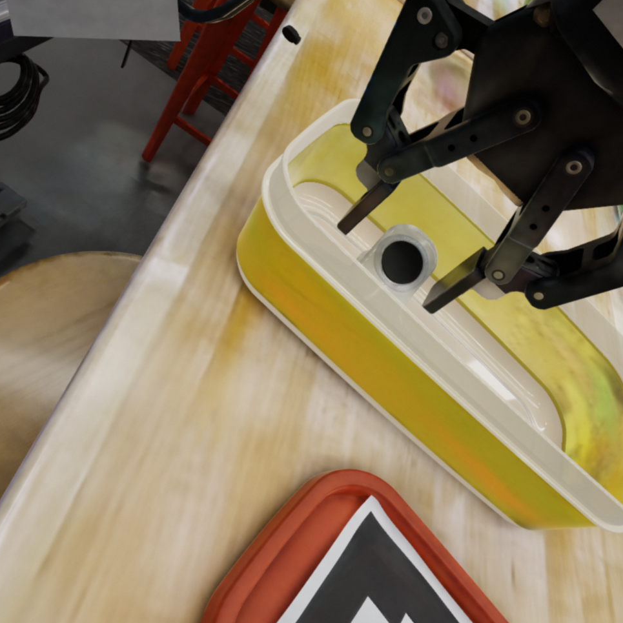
How far is the surface at 132,243 away from the surface at 26,445 (metres)?

0.985

What is the distance between the camera and the surface at 460,165 (metres)?

0.436

Now determine: the surface at 232,385 or the surface at 39,598, which is farther from the camera?

surface at 232,385

What's the z-distance of the surface at 279,62 from the camera (metres)?

0.366

